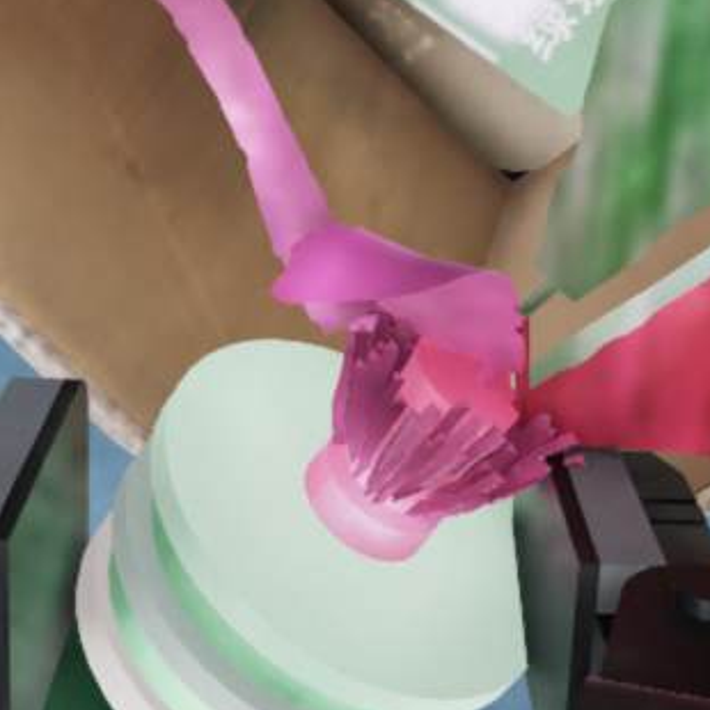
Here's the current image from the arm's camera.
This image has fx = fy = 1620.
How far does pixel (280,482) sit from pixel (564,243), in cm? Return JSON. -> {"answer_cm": 3.5}
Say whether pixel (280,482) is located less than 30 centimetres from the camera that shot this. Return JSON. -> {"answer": true}
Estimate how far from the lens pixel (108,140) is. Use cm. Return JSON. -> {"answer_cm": 26.8}
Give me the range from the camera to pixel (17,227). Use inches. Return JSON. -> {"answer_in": 9.5}
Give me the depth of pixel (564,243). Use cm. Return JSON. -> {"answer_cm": 13.3}
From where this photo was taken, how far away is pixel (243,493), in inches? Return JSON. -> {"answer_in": 5.7}
